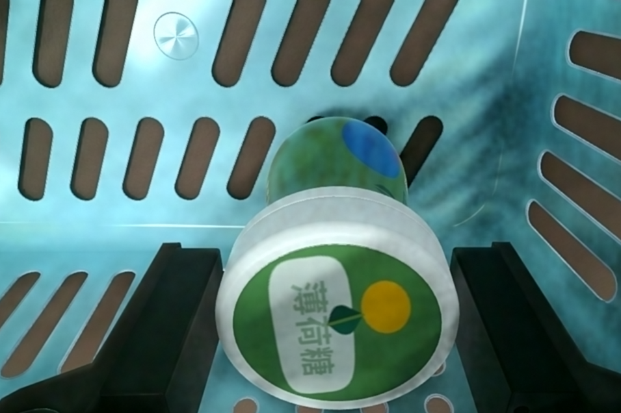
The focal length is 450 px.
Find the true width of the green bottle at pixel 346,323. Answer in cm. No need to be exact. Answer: ~5 centimetres.
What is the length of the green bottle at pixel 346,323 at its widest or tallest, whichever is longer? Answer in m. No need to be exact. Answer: ~0.08 metres.
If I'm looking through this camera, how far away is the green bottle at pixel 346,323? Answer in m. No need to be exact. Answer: ~0.10 metres.
